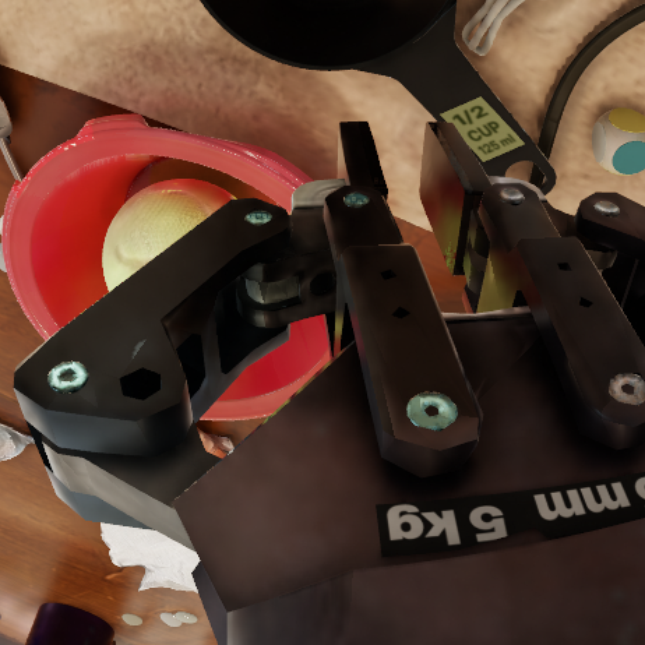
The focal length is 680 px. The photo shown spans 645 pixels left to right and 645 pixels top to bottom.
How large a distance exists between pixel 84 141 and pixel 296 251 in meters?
0.125

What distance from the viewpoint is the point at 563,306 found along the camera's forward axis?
0.304 feet

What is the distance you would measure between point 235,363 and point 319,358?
14.9 cm

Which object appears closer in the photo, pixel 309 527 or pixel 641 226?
pixel 309 527

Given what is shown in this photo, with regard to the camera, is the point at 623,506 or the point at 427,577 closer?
the point at 427,577

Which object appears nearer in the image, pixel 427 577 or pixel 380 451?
pixel 427 577

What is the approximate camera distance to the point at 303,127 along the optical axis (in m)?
0.248

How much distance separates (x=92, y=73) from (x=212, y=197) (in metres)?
0.071

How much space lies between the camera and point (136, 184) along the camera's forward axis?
27.5 cm

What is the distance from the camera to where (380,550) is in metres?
0.069

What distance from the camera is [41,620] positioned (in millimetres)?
601

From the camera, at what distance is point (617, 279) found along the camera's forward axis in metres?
0.134

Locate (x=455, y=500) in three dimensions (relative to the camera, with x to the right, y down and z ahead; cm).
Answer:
(1.5, 2.0, 7.4)

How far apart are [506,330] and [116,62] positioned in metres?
0.198

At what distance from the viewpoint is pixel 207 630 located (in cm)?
60.0

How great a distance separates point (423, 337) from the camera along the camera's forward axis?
88 millimetres

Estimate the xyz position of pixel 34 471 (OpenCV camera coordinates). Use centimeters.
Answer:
(-19.8, 11.2, 44.5)
